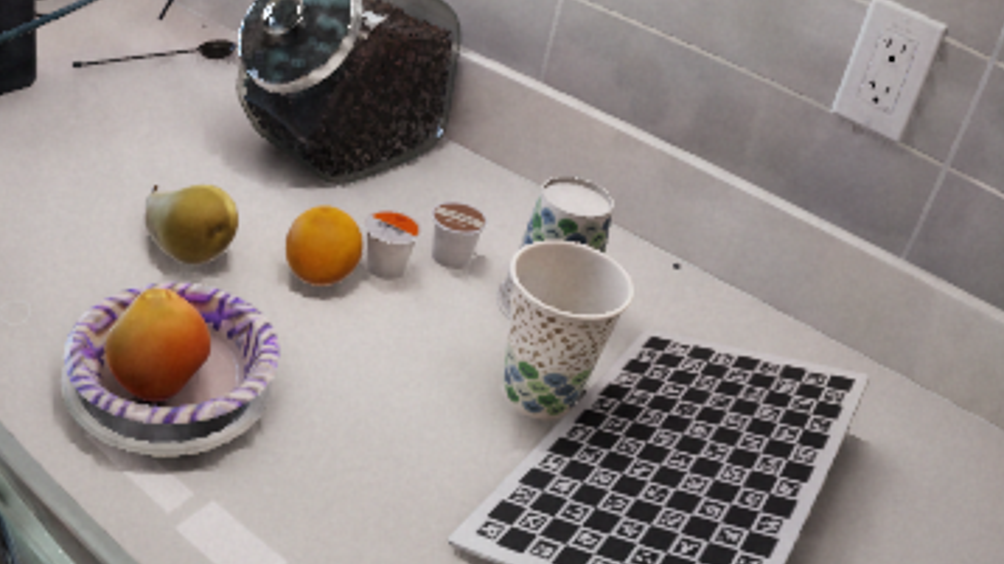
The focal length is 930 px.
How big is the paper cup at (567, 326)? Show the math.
Actual size: about 12.9 cm
Opposite edges: (561, 417), (574, 244)
Size in the image = sqrt((574 - 561)^2 + (417 - 244)^2) = 173 px
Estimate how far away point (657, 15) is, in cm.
84.7
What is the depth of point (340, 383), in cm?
67.0
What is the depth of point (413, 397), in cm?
67.3
